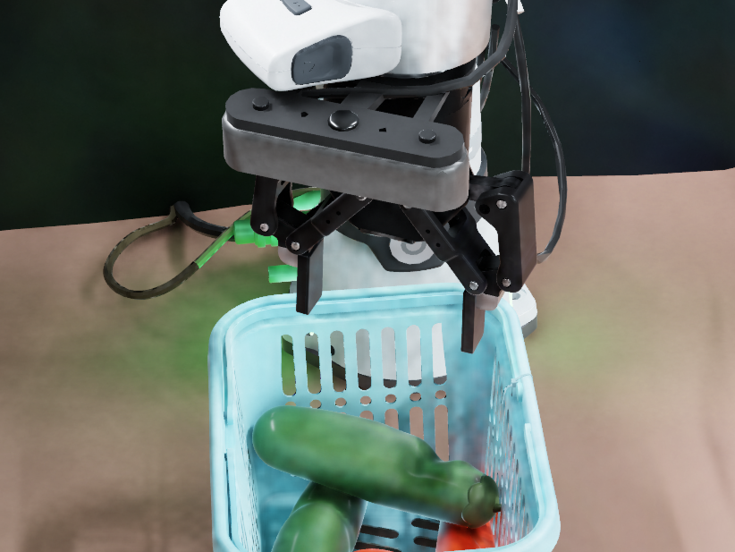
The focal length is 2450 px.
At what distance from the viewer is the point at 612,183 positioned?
1969 mm

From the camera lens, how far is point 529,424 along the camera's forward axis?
146.8 centimetres

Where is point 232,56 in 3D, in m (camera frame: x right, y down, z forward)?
(-0.104, -0.169, 1.893)

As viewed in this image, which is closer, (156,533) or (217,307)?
(156,533)

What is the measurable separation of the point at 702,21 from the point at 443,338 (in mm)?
436

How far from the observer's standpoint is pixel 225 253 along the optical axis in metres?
1.91

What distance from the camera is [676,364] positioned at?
1767 mm

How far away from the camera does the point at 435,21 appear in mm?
1167

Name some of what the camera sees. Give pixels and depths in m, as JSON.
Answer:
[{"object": "green cucumber", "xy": [310, 436], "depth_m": 1.584}]

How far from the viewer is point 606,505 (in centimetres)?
164.1

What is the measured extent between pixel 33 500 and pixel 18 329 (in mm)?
203

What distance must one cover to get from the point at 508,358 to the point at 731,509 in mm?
206

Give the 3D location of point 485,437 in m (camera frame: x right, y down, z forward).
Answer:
(0.078, 0.107, 1.622)

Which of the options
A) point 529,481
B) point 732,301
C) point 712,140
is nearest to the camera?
point 529,481

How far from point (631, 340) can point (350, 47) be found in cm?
67.9

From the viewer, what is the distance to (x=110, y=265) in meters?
1.86

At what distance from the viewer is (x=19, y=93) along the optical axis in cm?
188.8

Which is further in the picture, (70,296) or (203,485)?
(70,296)
